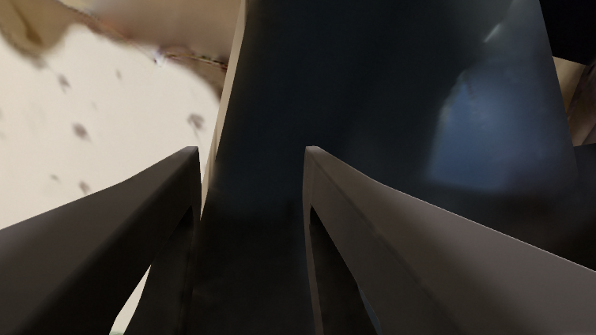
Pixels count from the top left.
- Estimate the camera's range to the surface at column 515, row 9. Report lengths in centimetres. Just the number.
= 11.6
- Give me the depth of the surface at column 213, row 179. Report lengths in centimetres. Just the number.
= 15.1
- Which sits in front relative to the camera, the surface at column 115, row 236 or the surface at column 195, row 294?
= surface at column 115, row 236
- Give me the depth of the surface at column 435, row 107. Report lengths in centimetres. Just the number.
= 13.5
- Camera-to-surface at column 514, row 229 range in centimetres? Just the number.
= 20.8
- Quick one: depth of the surface at column 44, row 306 in centimetres? Just the number.
= 3.4
